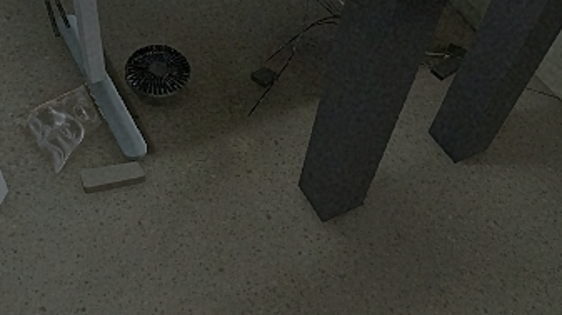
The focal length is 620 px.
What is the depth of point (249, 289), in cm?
161.5
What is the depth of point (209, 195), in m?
1.787
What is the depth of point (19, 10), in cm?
219.8
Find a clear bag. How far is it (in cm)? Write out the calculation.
Pixel: (49, 137)
Endpoints: (35, 146), (91, 101)
Size in pixels = √((91 − 35)² + (146 − 101)²) = 72 px
Real size ≈ 22.3 cm
Depth = focal length × real size / size in pixels = 620 × 22.3 / 72 = 192.0 cm
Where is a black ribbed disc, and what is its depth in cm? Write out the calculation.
Pixel: (155, 77)
Endpoints: (125, 75), (189, 75)
Size in pixels = 189 − 125 = 64 px
Real size ≈ 20.3 cm
Depth = focal length × real size / size in pixels = 620 × 20.3 / 64 = 196.7 cm
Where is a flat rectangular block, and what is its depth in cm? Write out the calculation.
Pixel: (102, 177)
Endpoints: (81, 182), (143, 170)
Size in pixels = √((143 − 81)² + (182 − 170)²) = 63 px
Real size ≈ 17.0 cm
Depth = focal length × real size / size in pixels = 620 × 17.0 / 63 = 167.3 cm
